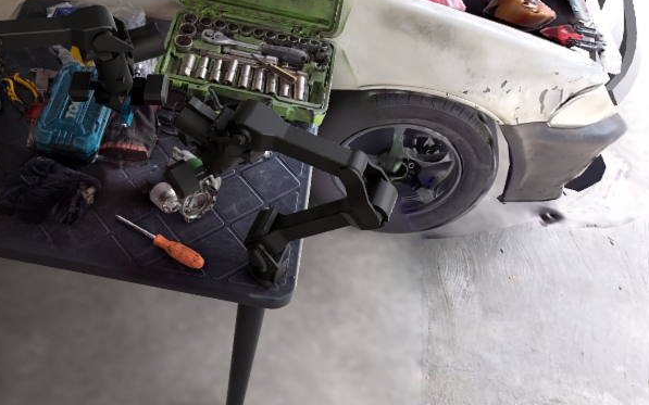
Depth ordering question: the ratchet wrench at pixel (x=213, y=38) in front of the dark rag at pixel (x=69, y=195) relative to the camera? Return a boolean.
false
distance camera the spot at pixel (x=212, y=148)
approx. 145 cm
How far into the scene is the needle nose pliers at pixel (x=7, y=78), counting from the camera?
approx. 186 cm
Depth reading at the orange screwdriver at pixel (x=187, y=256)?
approx. 164 cm
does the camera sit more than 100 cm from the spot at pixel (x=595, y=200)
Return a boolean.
true
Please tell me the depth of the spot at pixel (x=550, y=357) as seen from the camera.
approx. 250 cm
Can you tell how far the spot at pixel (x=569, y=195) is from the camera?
approx. 291 cm
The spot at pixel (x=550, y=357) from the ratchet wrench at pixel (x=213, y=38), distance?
approx. 134 cm
